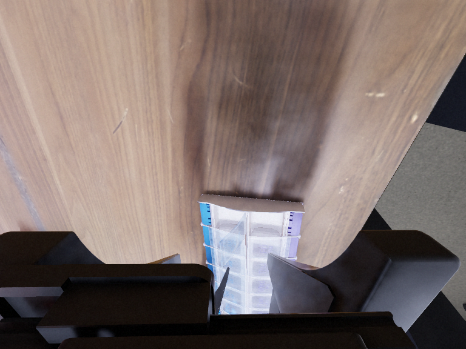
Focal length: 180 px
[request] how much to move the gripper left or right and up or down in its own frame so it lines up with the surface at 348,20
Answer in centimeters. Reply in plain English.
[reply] Move the gripper 8.9 cm right and 17.1 cm up.
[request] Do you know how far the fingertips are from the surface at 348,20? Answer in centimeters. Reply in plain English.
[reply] Estimated at 19.9 cm.
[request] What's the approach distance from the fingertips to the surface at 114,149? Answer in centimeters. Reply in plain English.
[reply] Approximately 10.3 cm.
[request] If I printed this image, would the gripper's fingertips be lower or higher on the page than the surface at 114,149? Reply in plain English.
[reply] In the image, the gripper's fingertips appear lower than the surface at 114,149.
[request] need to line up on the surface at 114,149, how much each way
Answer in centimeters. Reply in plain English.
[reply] Jog 13.0 cm left and 6.2 cm up.
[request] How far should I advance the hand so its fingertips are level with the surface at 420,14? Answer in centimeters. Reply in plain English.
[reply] The surface at 420,14: 4.1 cm.
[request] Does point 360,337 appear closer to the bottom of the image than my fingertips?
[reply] Yes.
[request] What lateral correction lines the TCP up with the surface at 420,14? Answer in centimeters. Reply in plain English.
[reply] Maybe 13.0 cm right.
